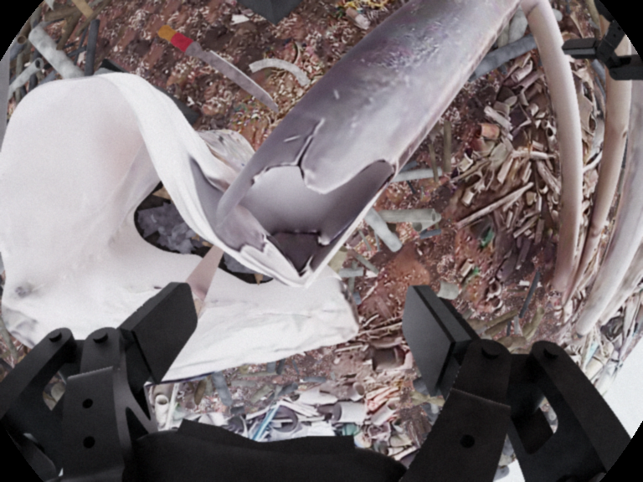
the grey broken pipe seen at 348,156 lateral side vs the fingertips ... Right
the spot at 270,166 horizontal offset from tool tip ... Left 2.7 centimeters
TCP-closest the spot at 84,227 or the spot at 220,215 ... The spot at 220,215
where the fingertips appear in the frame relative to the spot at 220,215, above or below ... Below
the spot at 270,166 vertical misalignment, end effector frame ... Up 5.3 centimeters
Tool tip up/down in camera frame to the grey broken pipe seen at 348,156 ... Up
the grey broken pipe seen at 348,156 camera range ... 17.3 centimeters
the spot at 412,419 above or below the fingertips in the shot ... Below
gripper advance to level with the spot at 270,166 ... 9.7 centimeters
